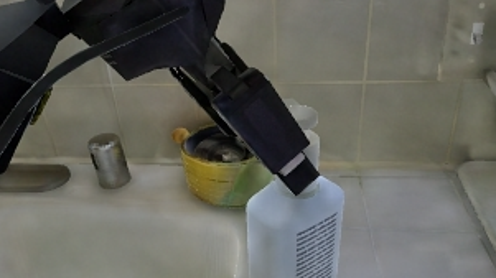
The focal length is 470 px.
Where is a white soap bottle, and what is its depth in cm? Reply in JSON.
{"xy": [292, 273], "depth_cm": 35.5}
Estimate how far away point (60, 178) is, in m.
0.640
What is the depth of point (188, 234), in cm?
59.1
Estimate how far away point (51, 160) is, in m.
0.701
